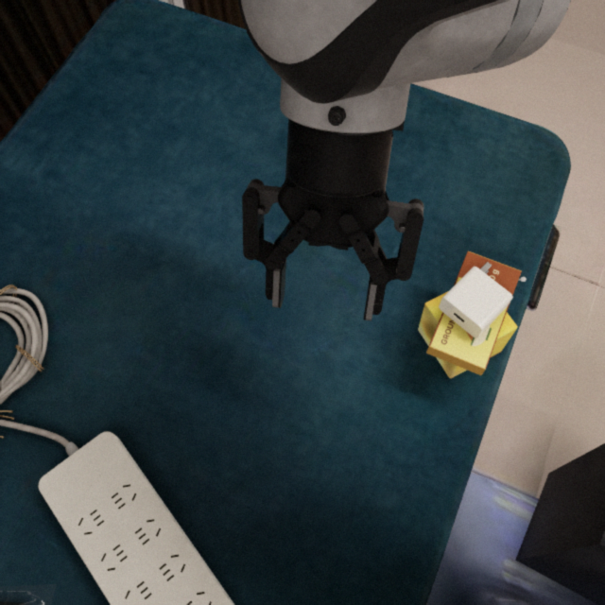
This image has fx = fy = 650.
**Which is the more distant of the white adapter located at 462,307 and the coiled power cord located at 32,337?**
the coiled power cord

**Which is the more distant of the spot at pixel 341,17 and the white power strip located at 127,559?**
the white power strip located at 127,559

**Which is the more distant of the spot at pixel 319,28 and the spot at pixel 94,223?**
the spot at pixel 94,223

**Which is the more distant of the spot at pixel 364,587 and the spot at pixel 164,285?**
the spot at pixel 164,285

**Tell me the distance between the spot at pixel 591,497 and the coiled power cord located at 32,337.**
66.5 centimeters

**I need to know if the spot at pixel 591,497 is closer than 100 centimeters to the camera. Answer yes or no.**
yes

